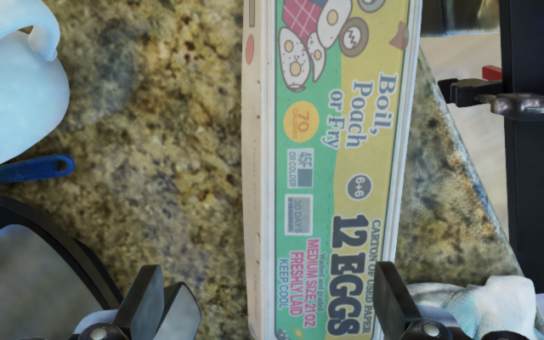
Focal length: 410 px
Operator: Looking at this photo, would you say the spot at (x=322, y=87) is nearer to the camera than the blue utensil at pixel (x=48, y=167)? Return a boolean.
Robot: True
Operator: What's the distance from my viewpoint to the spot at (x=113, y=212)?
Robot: About 331 mm.
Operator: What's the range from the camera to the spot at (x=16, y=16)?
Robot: About 190 mm.
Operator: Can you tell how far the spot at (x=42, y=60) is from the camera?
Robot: About 264 mm.
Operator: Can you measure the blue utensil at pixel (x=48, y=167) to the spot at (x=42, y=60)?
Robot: About 89 mm.
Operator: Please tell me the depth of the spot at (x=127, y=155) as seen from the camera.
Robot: About 317 mm.
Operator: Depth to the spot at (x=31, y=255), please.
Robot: About 260 mm.
